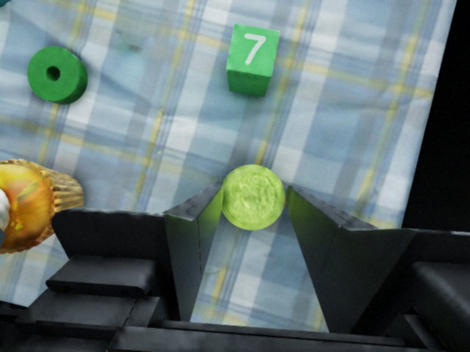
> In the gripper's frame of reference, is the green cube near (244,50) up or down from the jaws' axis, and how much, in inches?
Up: 3.3 in
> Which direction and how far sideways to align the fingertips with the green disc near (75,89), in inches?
Left: 5.6 in
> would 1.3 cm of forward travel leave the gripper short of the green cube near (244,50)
Yes
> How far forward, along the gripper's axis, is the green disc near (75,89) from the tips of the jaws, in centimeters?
4.5 cm
